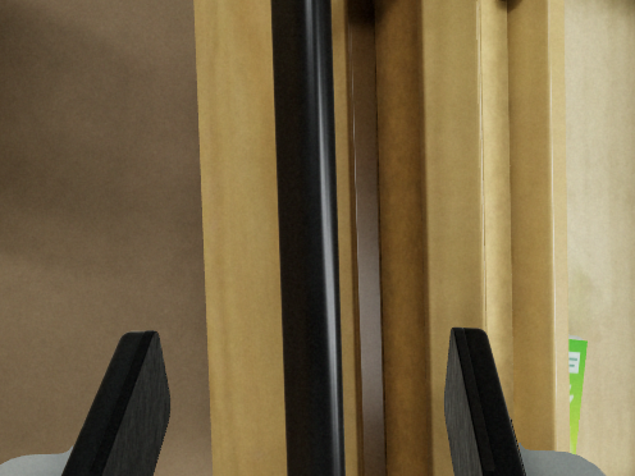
Say the depth of the surface at (x=374, y=143). Use centimeters.
19.4 centimeters.
please estimate depth for the surface at (x=106, y=288)
Use centimeters.
40.2 centimeters.
How far away does the surface at (x=401, y=338) sit from the point where this was shot, in centimeters?
19.0 centimeters.
